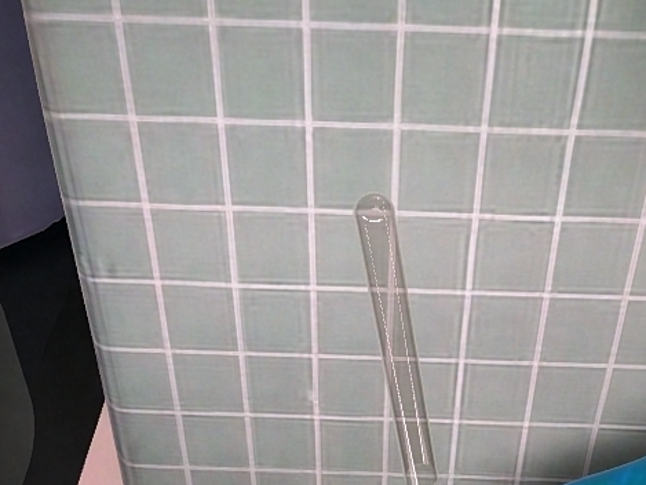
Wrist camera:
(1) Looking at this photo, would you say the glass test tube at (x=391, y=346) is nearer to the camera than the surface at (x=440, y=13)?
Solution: No
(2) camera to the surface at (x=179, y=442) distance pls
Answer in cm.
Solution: I'd estimate 58.0 centimeters.
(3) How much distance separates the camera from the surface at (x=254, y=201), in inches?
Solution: Somewhere near 18.5 inches.
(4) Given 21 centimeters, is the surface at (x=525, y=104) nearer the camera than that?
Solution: No
